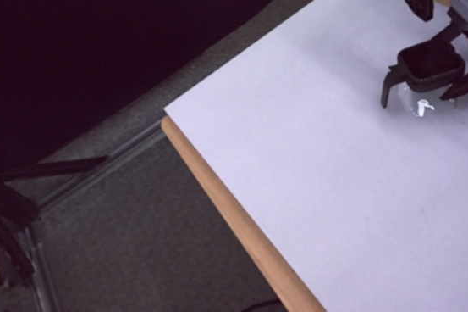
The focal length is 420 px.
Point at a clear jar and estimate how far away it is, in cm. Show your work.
Location: (413, 80)
Opposite edges: (415, 118), (432, 39)
Span in pixels = √((432 - 415)² + (118 - 39)²) = 81 px
Real span ≈ 11.8 cm
Depth = focal length · real span / span in pixels = 420 · 11.8 / 81 = 61.2 cm
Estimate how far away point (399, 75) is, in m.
0.587
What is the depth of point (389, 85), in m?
0.604
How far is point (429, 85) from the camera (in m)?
0.572
